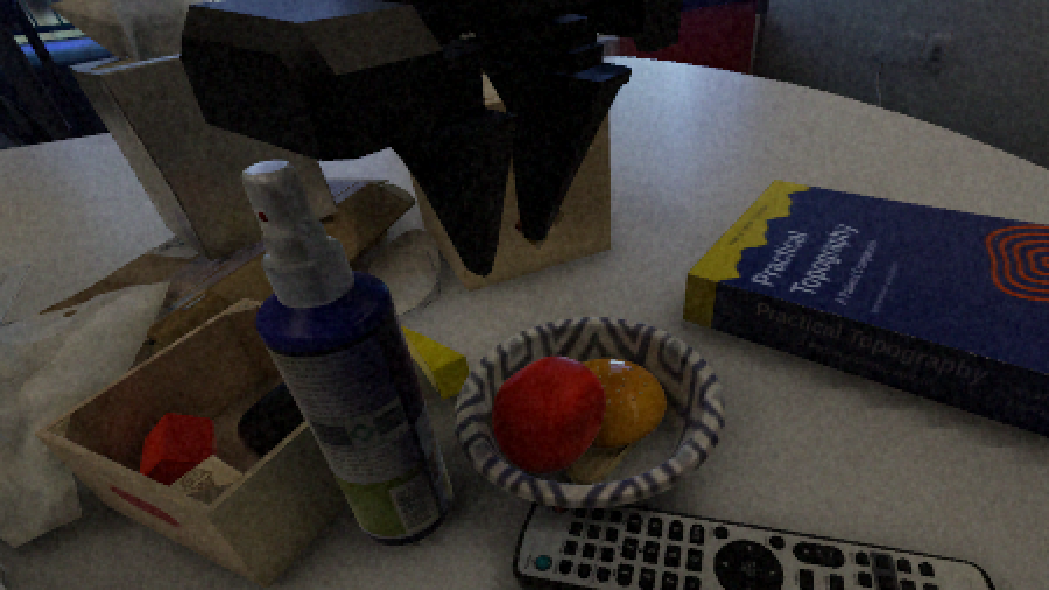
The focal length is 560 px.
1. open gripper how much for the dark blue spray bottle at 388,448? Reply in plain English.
Width-wise, the dark blue spray bottle at 388,448 comes in at 1.9 inches.
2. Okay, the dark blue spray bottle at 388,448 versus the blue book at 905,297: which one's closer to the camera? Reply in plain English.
Between the dark blue spray bottle at 388,448 and the blue book at 905,297, the one that comes first in depth is the dark blue spray bottle.
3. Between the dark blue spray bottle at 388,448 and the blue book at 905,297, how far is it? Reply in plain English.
Straight-line distance, the blue book at 905,297 to the dark blue spray bottle at 388,448: 13.0 inches.
